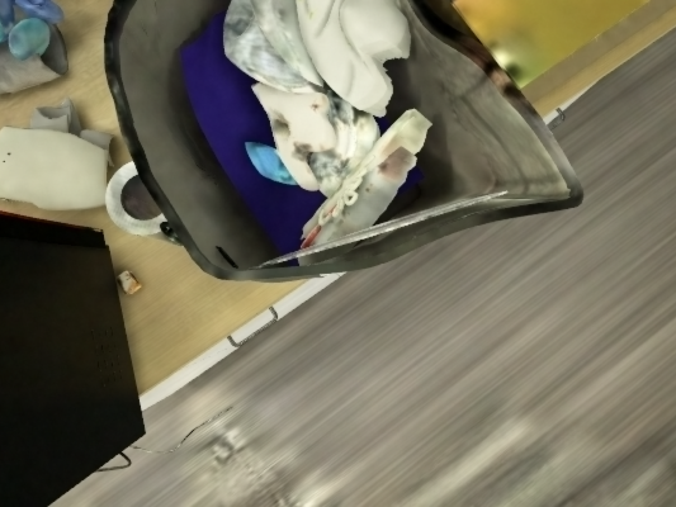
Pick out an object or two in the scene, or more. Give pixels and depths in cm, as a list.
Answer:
- white cover (43, 154): 60.6 cm

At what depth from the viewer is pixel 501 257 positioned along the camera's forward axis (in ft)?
4.877

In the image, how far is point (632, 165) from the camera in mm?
1506

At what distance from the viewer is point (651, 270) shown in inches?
57.48

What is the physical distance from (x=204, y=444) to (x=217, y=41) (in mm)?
1458

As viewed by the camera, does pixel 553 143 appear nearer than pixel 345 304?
Yes

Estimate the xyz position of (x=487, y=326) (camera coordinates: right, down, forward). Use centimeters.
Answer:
(60.2, 29.3, 146.1)

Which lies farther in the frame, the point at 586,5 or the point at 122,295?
the point at 122,295

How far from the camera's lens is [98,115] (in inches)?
26.59

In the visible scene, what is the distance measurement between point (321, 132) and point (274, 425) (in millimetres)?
1335

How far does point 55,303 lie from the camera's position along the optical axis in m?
0.489

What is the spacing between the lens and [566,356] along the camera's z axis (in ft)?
4.719

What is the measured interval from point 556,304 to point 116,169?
60.44 inches

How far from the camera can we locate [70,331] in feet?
1.650

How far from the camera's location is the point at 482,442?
141.8cm

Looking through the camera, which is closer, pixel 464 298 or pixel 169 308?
pixel 169 308

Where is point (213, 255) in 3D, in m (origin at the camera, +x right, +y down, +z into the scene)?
(-0.116, 0.002, 0.359)

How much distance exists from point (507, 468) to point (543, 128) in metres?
1.514
